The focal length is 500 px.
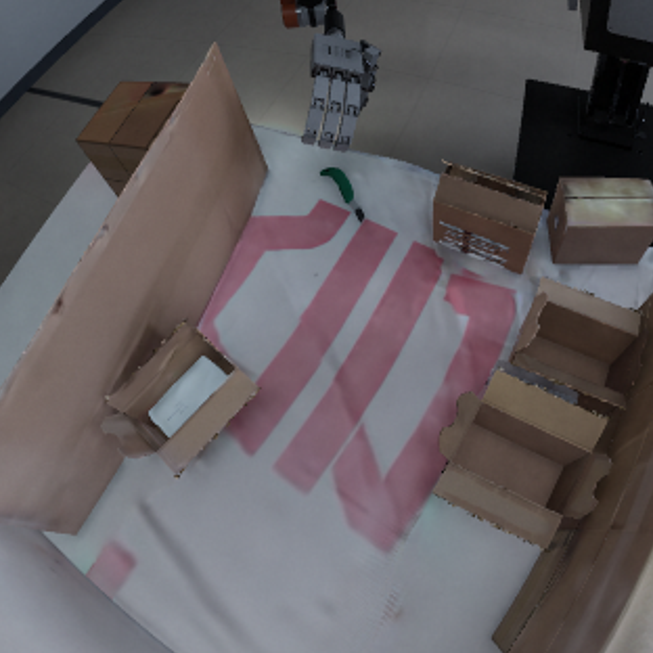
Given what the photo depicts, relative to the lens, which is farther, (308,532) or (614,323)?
(308,532)

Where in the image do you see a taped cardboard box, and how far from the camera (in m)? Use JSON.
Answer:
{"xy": [580, 210], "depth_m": 0.875}

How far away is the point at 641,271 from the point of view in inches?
37.90

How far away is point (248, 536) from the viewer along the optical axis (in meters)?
0.879

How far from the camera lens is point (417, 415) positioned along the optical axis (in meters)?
0.933

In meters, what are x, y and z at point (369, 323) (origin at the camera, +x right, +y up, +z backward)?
(0.087, 0.005, -1.023)

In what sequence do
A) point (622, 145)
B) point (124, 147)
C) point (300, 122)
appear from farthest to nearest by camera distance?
1. point (300, 122)
2. point (622, 145)
3. point (124, 147)

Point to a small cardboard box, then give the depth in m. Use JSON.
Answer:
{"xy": [490, 208], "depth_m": 0.902}

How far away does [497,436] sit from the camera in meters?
0.890

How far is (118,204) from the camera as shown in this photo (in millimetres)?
701

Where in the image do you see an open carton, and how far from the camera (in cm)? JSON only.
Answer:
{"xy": [147, 388], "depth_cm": 88.0}

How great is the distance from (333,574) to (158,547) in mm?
335

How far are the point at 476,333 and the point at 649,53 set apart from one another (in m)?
0.643

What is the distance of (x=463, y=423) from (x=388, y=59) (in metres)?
1.813

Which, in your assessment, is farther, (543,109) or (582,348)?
(543,109)

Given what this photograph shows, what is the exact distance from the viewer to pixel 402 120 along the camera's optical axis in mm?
1850

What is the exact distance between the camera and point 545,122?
128.3 cm

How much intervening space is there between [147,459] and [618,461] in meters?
0.842

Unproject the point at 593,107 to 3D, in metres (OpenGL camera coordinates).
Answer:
(0.761, 0.536, -1.167)

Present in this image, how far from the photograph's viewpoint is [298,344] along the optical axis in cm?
102.7
